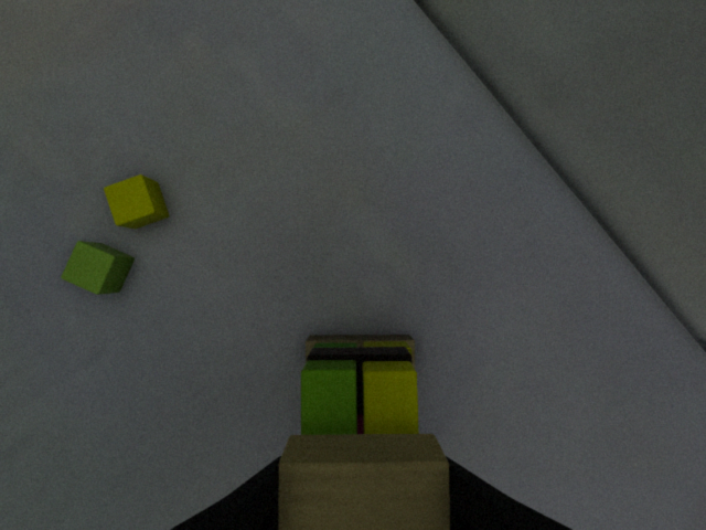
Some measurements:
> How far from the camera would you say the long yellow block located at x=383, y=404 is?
around 118 millimeters
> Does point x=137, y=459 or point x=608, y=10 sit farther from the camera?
point x=137, y=459
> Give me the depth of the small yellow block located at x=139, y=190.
around 167 millimeters
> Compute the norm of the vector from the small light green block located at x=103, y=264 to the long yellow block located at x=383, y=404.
around 199 millimeters
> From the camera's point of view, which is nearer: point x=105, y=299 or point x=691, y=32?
point x=691, y=32
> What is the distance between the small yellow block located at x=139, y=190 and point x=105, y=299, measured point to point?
around 86 millimeters
